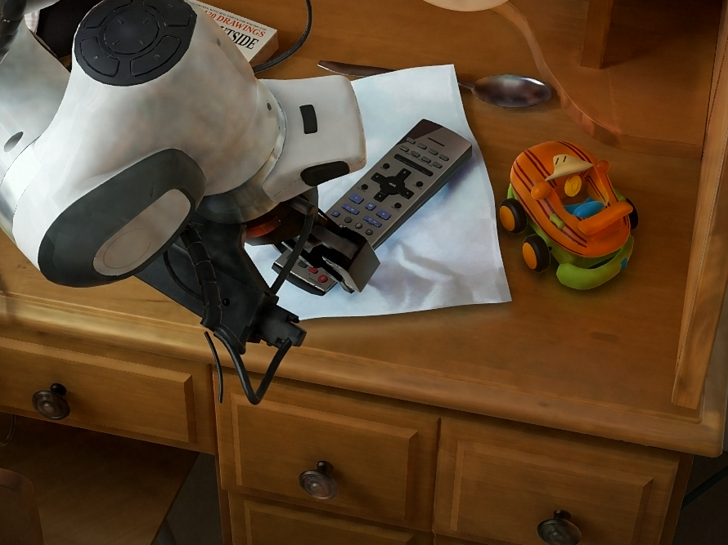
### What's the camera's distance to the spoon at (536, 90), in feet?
Roughly 4.5 ft from the viewpoint.

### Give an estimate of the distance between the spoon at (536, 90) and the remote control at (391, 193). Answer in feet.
Looks like 0.6 ft.

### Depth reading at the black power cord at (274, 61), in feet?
4.4 ft from the camera.

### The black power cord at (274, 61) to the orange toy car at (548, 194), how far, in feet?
~0.9 ft

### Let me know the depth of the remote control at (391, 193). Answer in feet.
Approximately 4.1 ft.

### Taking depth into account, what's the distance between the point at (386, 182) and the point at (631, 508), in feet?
Somewhere around 1.0 ft.

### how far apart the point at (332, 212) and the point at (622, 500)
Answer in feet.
It's about 1.0 ft.

